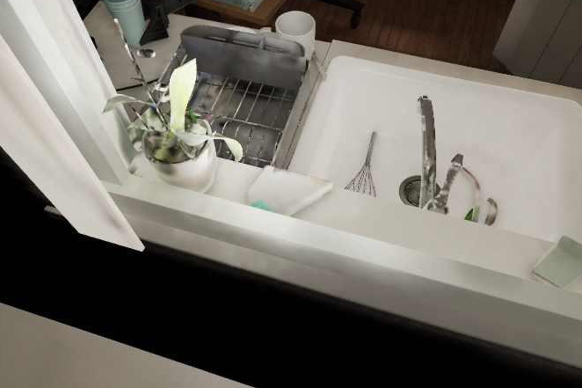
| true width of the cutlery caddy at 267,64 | 4.3 in |
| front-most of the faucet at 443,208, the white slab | the white slab |
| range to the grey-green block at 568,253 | 21.2 in |
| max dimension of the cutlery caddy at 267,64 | 11.8 in |
